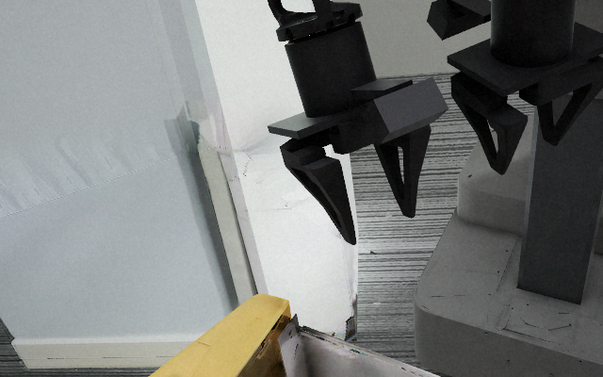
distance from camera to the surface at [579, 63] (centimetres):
47.5
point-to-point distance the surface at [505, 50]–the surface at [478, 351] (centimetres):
96.7
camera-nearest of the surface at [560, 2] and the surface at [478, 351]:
surface at [560, 2]
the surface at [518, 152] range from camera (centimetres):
138.3
